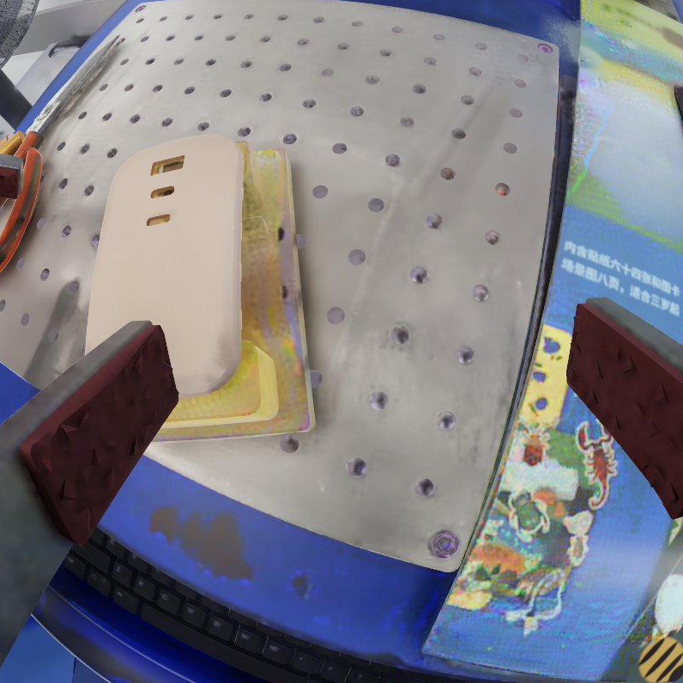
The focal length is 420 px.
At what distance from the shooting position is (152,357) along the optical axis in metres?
0.069

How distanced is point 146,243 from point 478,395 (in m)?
0.120

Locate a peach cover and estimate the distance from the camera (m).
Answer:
[136, 256], 0.119 m

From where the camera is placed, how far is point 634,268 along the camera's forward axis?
14.2cm

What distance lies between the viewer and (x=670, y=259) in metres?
0.141

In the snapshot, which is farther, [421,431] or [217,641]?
[217,641]

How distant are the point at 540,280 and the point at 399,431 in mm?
82

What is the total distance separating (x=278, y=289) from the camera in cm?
14.1

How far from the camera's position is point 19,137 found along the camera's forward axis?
0.612ft

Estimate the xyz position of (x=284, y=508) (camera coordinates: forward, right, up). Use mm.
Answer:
(136, -20, -57)

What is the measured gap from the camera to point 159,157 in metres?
0.129

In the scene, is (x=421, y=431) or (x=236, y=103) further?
(x=236, y=103)

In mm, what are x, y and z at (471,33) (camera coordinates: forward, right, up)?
(183, 72, 170)

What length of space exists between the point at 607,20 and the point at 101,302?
0.326 m

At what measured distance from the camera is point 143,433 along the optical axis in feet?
0.212

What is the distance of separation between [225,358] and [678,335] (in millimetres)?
168

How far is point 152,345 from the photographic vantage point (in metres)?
0.070

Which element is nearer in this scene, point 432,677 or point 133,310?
point 133,310
